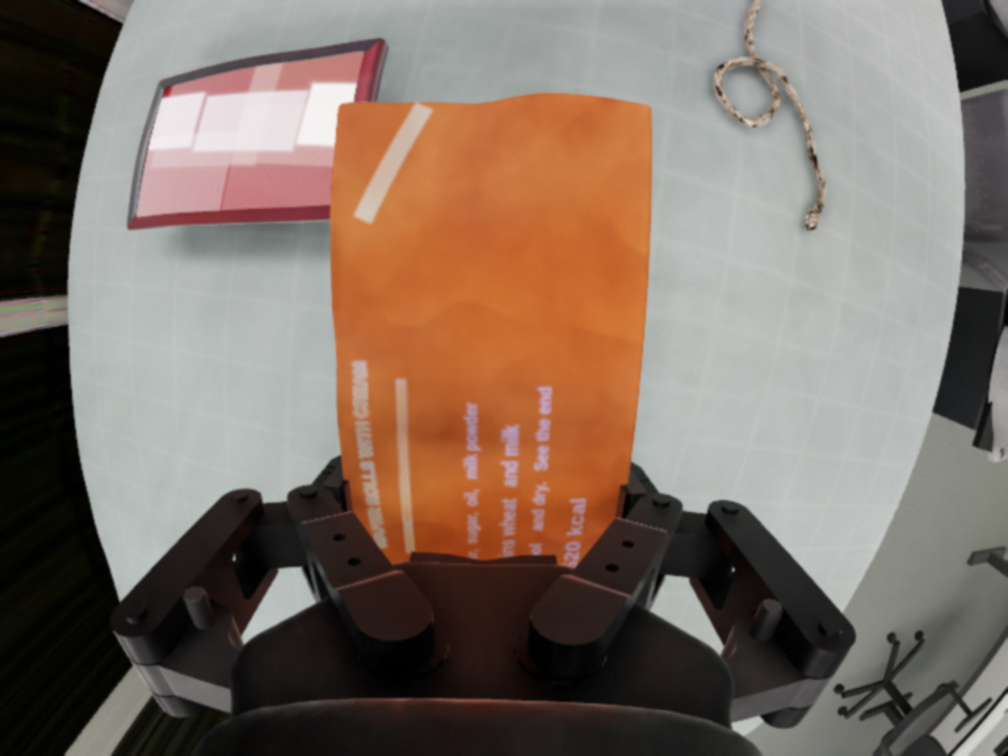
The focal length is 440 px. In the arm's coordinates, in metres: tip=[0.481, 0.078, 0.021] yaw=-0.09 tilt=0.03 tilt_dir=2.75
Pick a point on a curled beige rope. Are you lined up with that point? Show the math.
Curled beige rope: pixel (811, 226)
Where the gripper would land: (486, 457)
Error right in the picture ~ 0.184 m
Error up in the picture ~ 0.114 m
Picture right, in the arm's axes = (cos(yaw), sin(yaw)) = (cos(-0.09), sin(-0.09)) = (0.996, -0.090)
Picture up, in the arm's axes = (-sin(yaw), cos(yaw)) = (0.090, 0.996)
Move = error right * picture right + error up * picture up = 0.184 * (0.996, -0.090) + 0.114 * (0.090, 0.996) = (0.194, 0.097) m
Goal = tip + move = (0.481, 0.078) + (0.194, 0.097) = (0.675, 0.175) m
Length of the move = sqrt(0.194**2 + 0.097**2) = 0.217 m
Lined up (within 0.02 m)? 0.217 >= 0.02, so no
